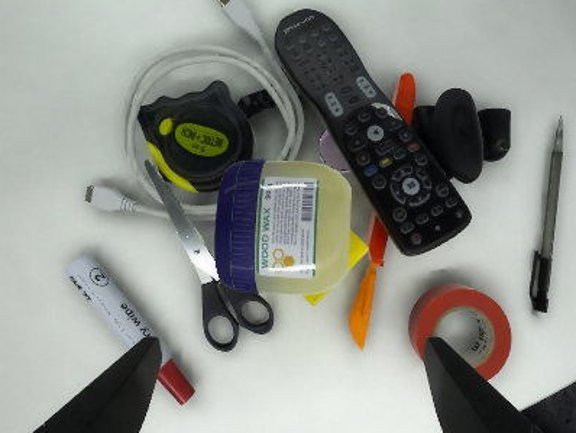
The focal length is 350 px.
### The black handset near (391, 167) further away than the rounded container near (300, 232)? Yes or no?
Yes

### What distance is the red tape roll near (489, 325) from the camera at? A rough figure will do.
24 cm

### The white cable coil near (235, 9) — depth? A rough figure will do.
25 cm

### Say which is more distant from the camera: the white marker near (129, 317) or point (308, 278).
The white marker near (129, 317)

